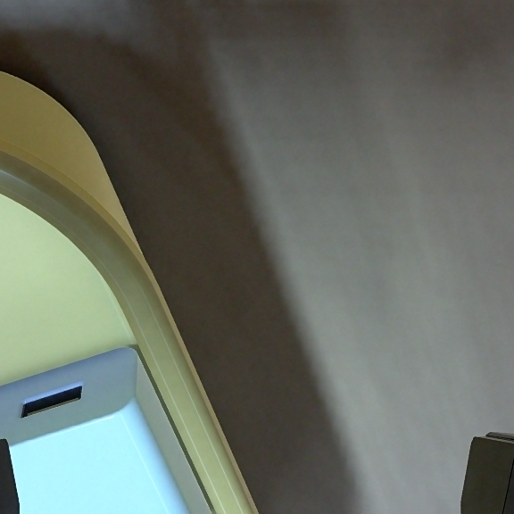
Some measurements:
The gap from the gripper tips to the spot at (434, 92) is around 10.7 centimeters.
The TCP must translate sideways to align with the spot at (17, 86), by 3.8 centimeters to the left.
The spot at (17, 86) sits 18.6 centimeters from the camera.
